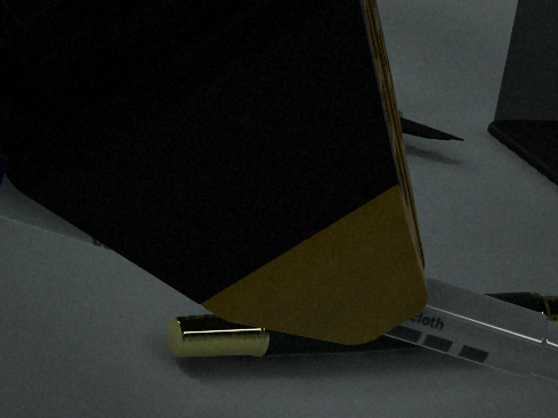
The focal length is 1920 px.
> How far are the dark green fountain pen near (436, 133) and the point at (349, 253) from each other, in millimeters? Reply in plain English.
I get 275 millimetres.
> Report the point-to-point distance between the point at (465, 120) and the point at (350, 407). [millimeters] Reply in plain English.
214 millimetres or so.
> What is the depth value of the point at (494, 396), in millimeters? Reply in plain English.
Estimated at 420 millimetres.
> Find the distance between the point at (527, 195) and the camera. [millimeters] Reply in plain English.
The point at (527, 195) sits about 546 millimetres away.
> how far is the point at (494, 396) from the point at (236, 126) in real life
[millimeters] Reply in plain English.
The distance is about 157 millimetres.
> What distance is the point at (519, 254) from the camera at, in millimeters? Reply in plain English.
That's 502 millimetres.
> Find the distance between the point at (527, 195) and the point at (519, 254). [millimeters] Reply in plain English.
I get 47 millimetres.
